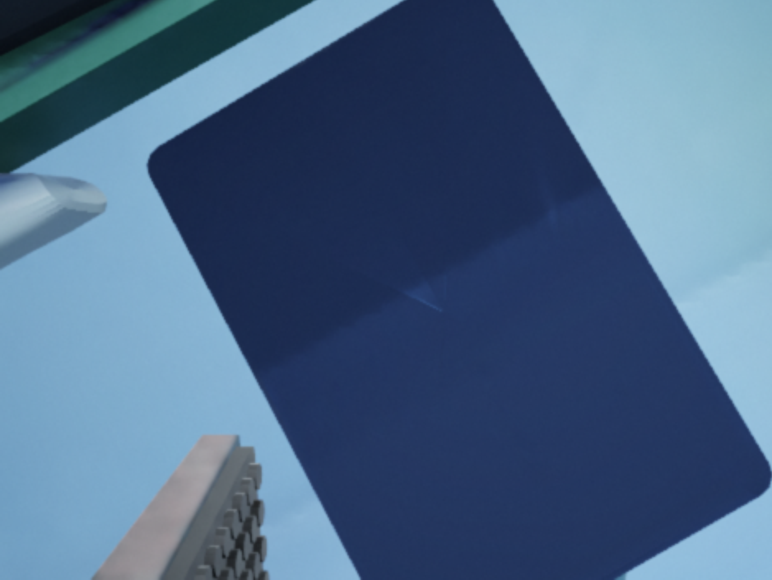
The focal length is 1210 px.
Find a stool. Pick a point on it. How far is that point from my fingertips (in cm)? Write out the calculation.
Where the fingertips would meet: pixel (633, 461), depth ≈ 16.3 cm
Stool: pixel (469, 391), depth ≈ 63.8 cm
Forward = object depth - fingertip depth = 63.8 - 16.3 = 47.5 cm
Right of the fingertips ≈ -4.4 cm
Down from the fingertips ≈ 3.3 cm
Total distance = √(forward² + right² + down²) = √(47.5² + (-4.4)² + 3.3²) = 47.8 cm
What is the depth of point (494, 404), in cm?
63.5
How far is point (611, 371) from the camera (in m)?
0.630
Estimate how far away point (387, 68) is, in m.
0.665
